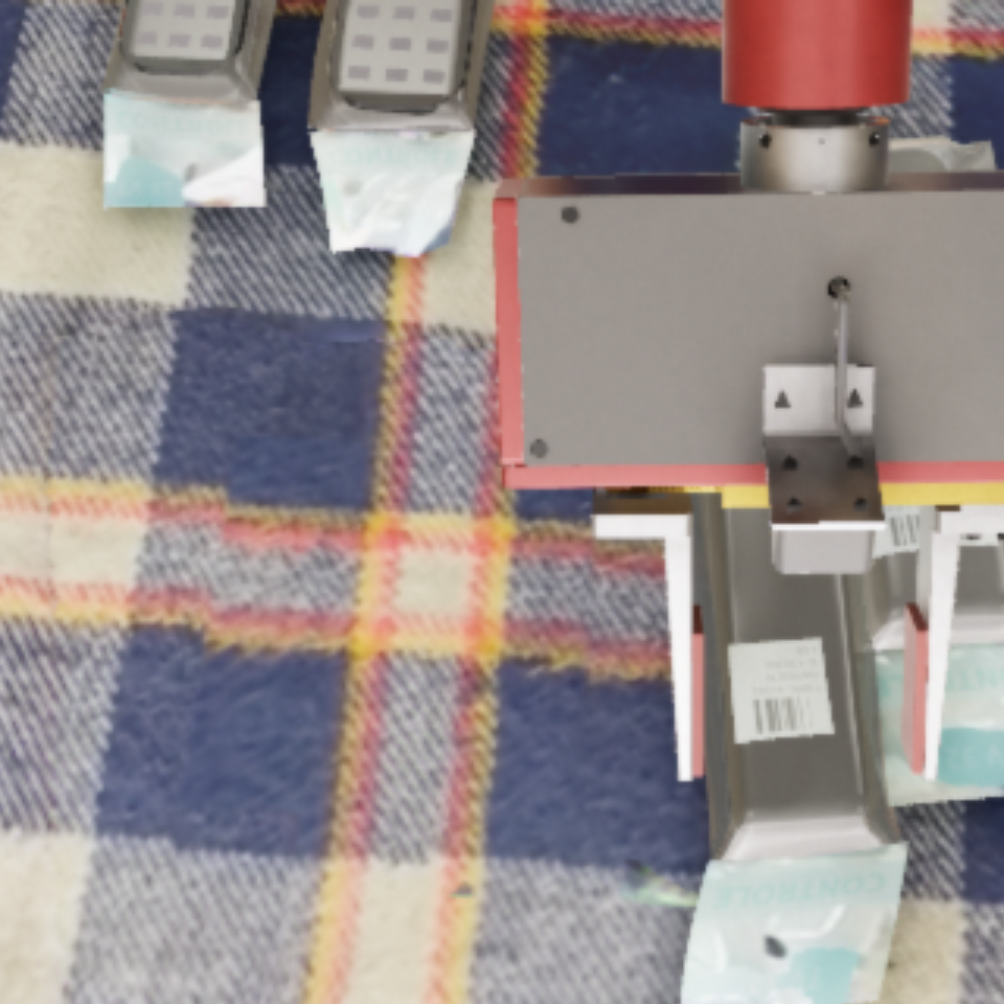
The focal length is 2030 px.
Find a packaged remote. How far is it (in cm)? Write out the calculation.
Location: (174, 142)
Edge pixels: (103, 103), (259, 103)
Apparent span = 259 − 103 = 156 px
Physical span ≈ 5.2 cm
Distance = focal length × physical span ÷ apparent span = 2030 × 5.2 ÷ 156 = 67.7 cm
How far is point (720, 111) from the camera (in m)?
0.682
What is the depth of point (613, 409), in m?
0.510
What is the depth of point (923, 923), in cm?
57.8
